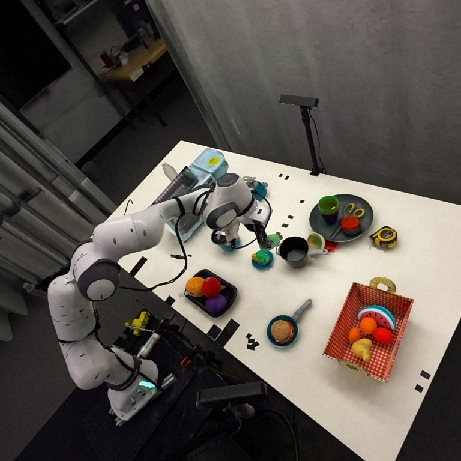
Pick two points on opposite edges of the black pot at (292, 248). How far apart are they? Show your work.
Actual span ≈ 11.9 cm
Edges: (293, 236), (307, 263)
Apparent span = √((307 − 293)² + (263 − 236)²) = 30 px
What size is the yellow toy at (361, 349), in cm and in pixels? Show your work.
Actual span ≈ 5.5 cm
Edges: (351, 348), (370, 350)
Apparent span = √((370 − 351)² + (350 − 348)²) = 19 px
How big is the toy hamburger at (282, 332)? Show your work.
Actual span ≈ 8.1 cm
Edges: (277, 321), (287, 342)
Apparent span = √((287 − 277)² + (342 − 321)²) = 23 px
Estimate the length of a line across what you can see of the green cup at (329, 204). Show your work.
Actual span ≈ 7.8 cm
Edges: (318, 204), (337, 204)
Apparent span = 337 − 318 = 19 px
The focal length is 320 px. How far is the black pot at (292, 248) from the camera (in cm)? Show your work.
Distance from the camera = focal length × actual span / apparent span = 320 × 11.9 / 30 = 126.9 cm
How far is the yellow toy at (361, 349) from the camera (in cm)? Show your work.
Distance from the camera = focal length × actual span / apparent span = 320 × 5.5 / 19 = 92.6 cm
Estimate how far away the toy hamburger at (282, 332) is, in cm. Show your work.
Distance from the camera = focal length × actual span / apparent span = 320 × 8.1 / 23 = 112.7 cm
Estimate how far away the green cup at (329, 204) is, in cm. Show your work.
Distance from the camera = focal length × actual span / apparent span = 320 × 7.8 / 19 = 131.4 cm
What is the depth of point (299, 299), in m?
1.216
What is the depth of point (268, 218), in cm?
100.3
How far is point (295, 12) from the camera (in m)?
1.470
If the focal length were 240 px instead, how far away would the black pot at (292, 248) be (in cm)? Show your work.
Distance from the camera = focal length × actual span / apparent span = 240 × 11.9 / 30 = 95.2 cm
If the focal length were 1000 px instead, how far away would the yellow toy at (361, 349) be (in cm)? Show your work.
Distance from the camera = focal length × actual span / apparent span = 1000 × 5.5 / 19 = 289.5 cm
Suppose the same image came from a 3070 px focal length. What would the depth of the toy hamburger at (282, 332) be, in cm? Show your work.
Distance from the camera = focal length × actual span / apparent span = 3070 × 8.1 / 23 = 1081.2 cm
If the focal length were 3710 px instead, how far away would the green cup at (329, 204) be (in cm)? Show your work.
Distance from the camera = focal length × actual span / apparent span = 3710 × 7.8 / 19 = 1523.1 cm
